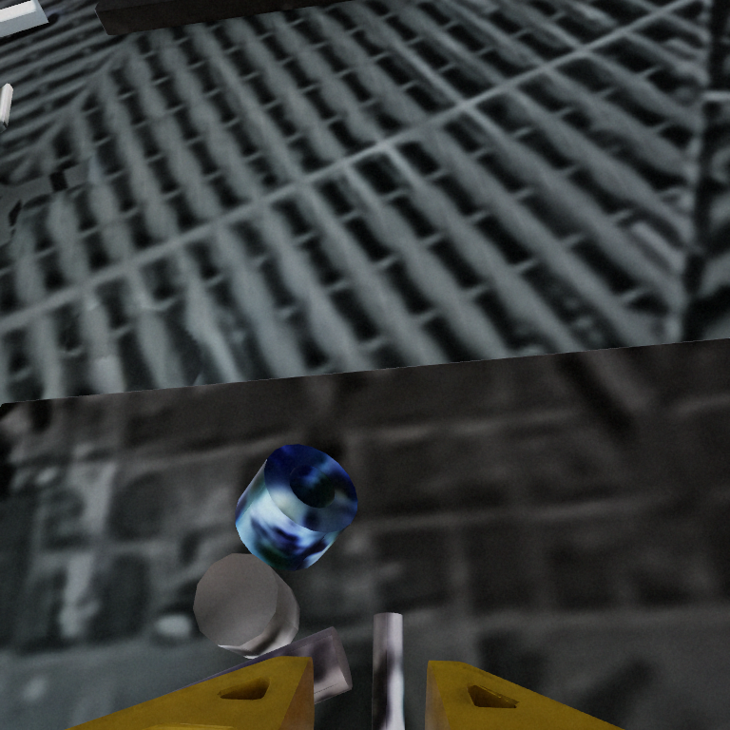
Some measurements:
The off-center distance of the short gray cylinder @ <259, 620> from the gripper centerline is 1.7 cm to the left.
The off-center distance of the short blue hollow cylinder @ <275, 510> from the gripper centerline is 1.6 cm to the left.
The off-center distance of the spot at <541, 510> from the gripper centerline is 3.0 cm to the right.
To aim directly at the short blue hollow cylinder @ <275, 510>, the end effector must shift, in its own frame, up.
